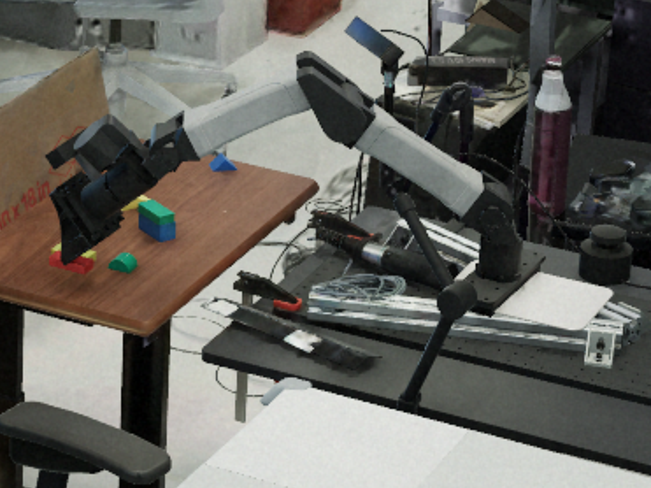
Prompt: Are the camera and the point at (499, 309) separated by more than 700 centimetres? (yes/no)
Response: no

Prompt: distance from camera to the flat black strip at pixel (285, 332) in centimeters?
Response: 439 centimetres

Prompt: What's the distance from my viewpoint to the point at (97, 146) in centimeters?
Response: 433 centimetres

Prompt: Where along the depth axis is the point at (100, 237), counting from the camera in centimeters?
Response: 442 centimetres

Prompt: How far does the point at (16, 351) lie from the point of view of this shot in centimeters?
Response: 455 centimetres

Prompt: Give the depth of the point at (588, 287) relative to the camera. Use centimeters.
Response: 449 centimetres

